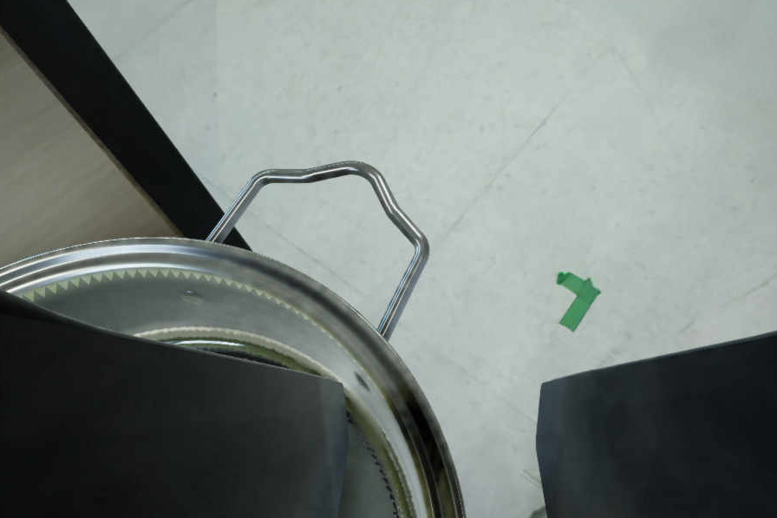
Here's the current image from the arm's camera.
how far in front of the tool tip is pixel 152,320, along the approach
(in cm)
3.0
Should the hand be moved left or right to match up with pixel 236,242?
left
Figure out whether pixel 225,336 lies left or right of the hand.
left
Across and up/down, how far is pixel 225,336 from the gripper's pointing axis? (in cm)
4.1 to the left, then 1.1 down
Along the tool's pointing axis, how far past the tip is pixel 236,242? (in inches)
10.0
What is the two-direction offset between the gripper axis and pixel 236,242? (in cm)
11.2 to the left, then 10.9 down
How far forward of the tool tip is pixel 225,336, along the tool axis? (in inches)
1.3
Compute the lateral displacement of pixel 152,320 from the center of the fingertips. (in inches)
2.1 to the left
